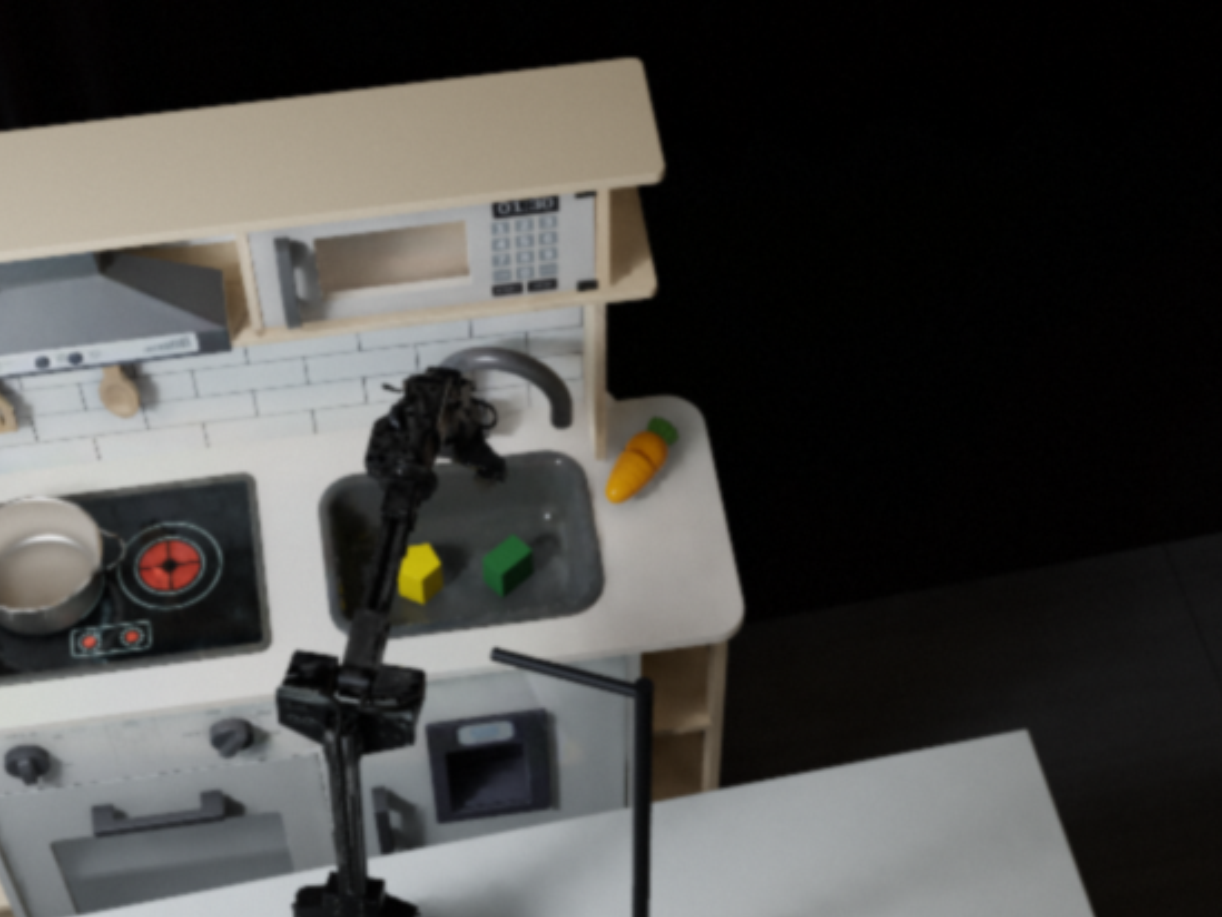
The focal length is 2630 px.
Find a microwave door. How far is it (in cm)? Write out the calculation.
Location: (303, 274)
Opposite edges: (256, 282), (594, 241)
Apparent size = √((594 - 256)² + (282 - 241)²) = 340 px
Physical size ≈ 27.1 cm
Depth = focal length × physical size / apparent size = 2630 × 27.1 / 340 = 209.6 cm
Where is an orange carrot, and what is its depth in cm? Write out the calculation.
Location: (646, 457)
Opposite edges: (607, 499), (671, 423)
Apparent size = √((671 - 607)² + (499 - 423)²) = 99 px
Physical size ≈ 9.3 cm
Depth = focal length × physical size / apparent size = 2630 × 9.3 / 99 = 247.1 cm
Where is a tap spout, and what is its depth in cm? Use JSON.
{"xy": [510, 357], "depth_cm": 228.0}
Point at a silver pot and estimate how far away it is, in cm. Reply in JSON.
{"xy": [47, 579], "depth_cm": 233.6}
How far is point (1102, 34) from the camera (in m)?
3.189
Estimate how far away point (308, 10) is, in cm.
302.2
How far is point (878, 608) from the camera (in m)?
2.977
